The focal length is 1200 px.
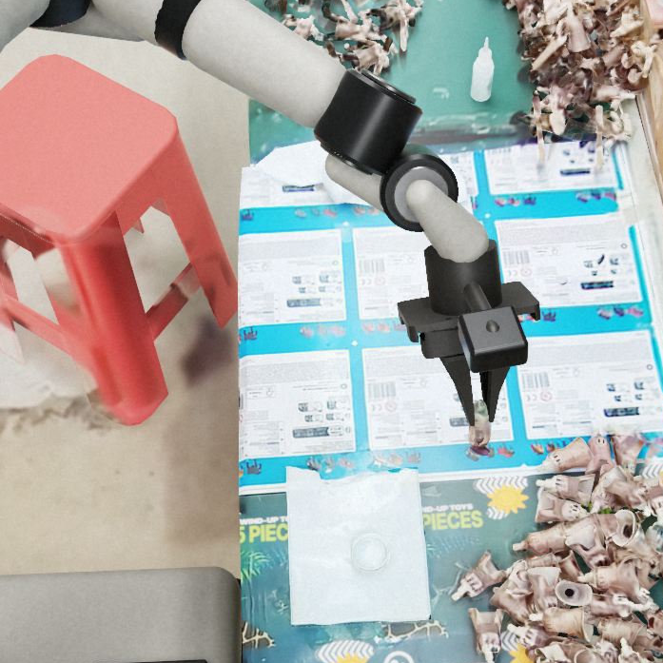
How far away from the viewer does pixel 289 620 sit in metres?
1.021

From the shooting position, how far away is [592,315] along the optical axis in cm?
116.4

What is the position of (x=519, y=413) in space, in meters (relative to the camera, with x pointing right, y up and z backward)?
(0.175, -0.076, -1.113)

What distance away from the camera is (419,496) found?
3.515ft

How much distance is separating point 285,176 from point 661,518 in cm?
51.4

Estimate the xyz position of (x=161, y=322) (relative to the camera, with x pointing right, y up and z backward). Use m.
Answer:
(-0.259, 0.013, -1.851)

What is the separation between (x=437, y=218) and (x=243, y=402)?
13.34 inches

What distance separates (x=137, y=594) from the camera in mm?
1600

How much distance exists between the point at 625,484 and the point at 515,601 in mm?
142

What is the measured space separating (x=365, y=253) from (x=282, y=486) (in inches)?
10.35

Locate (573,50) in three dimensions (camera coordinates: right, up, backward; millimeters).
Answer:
(257, 298, -1274)

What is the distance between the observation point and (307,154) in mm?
1268

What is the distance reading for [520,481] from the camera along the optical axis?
3.537 ft

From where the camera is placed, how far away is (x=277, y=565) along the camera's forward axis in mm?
1046

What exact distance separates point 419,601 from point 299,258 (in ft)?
1.220

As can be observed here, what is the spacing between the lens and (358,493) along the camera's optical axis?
1074mm

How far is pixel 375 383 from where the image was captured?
1.133m

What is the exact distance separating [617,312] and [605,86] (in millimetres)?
274
